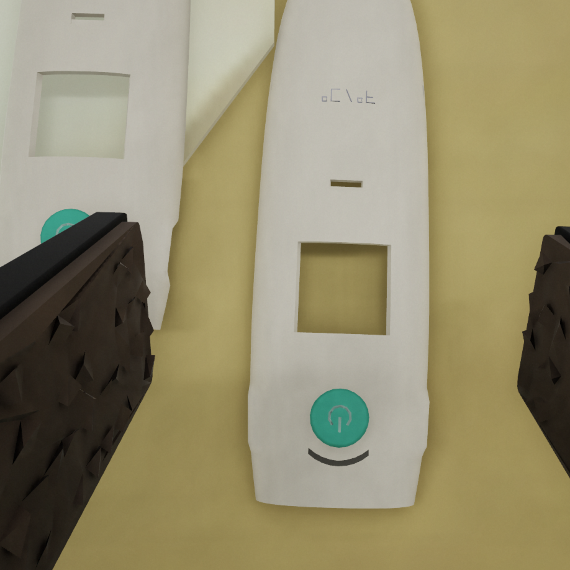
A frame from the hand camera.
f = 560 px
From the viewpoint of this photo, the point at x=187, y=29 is five inches away.
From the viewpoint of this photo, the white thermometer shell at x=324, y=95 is five inches away.
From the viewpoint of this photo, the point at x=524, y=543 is five inches away.
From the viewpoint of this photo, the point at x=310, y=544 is five inches away.
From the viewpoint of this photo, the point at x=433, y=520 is five inches away.
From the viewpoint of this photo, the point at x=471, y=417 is five inches away.
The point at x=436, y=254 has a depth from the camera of five inches.
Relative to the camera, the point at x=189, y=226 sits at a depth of five inches.
